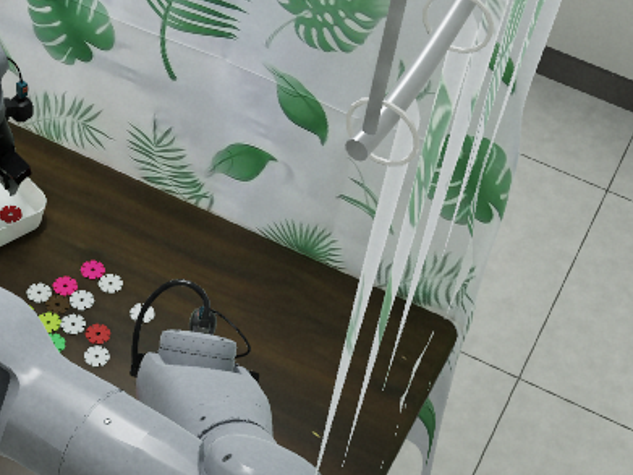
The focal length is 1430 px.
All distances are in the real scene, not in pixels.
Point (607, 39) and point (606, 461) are 1.1 m apart.
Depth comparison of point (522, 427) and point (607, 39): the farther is point (607, 39).
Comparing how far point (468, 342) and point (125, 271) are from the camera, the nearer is point (125, 271).
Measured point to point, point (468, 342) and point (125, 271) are 1.1 m apart.
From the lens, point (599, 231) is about 3.1 m away.
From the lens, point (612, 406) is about 2.8 m away.
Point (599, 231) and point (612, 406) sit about 0.5 m from each other.
